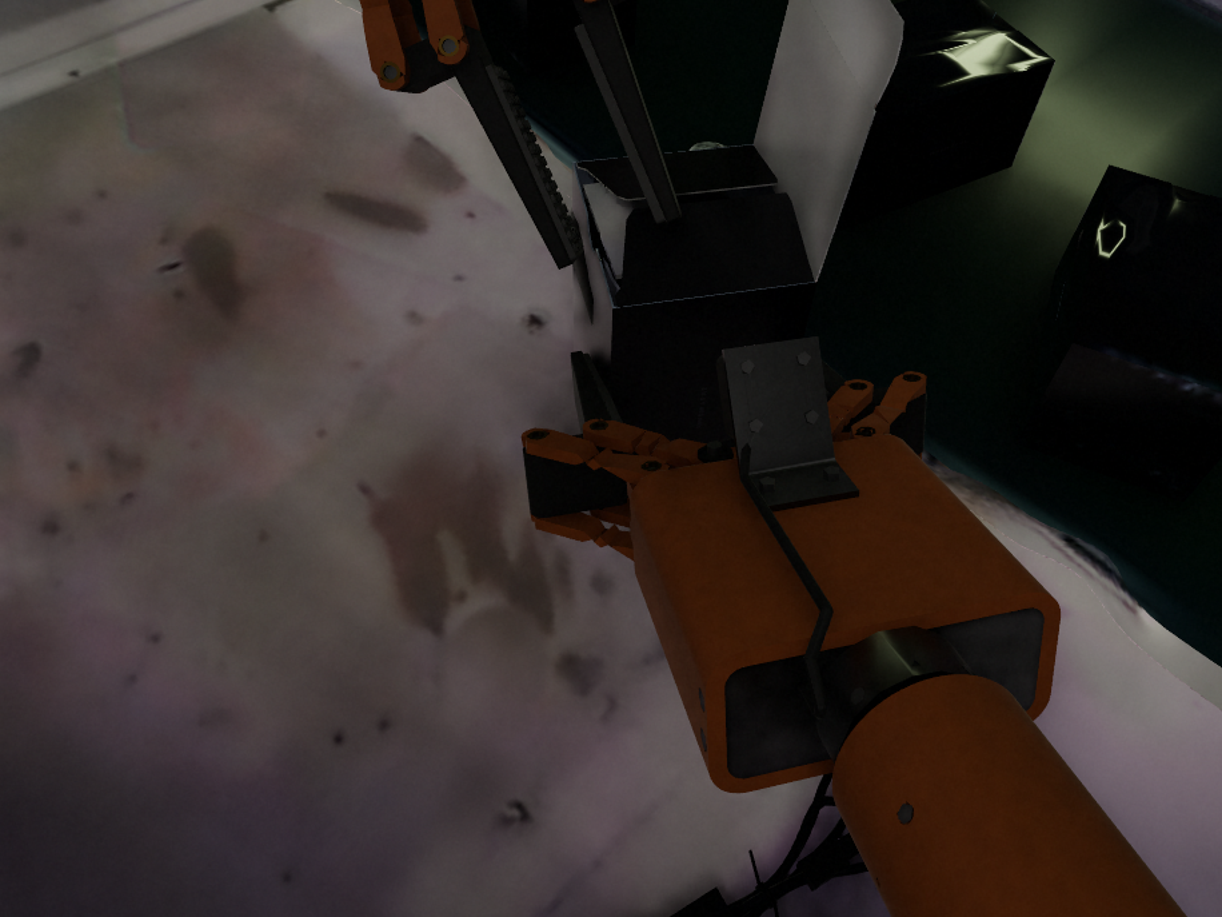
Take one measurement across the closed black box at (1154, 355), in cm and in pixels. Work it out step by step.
Real size: about 13.1 cm
Endpoints: (1118, 478), (1203, 193)
Apparent size = sqrt((1203 - 1118)^2 + (478 - 193)^2) = 297 px
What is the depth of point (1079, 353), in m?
0.408
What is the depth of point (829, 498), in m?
0.276
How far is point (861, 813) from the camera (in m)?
0.202
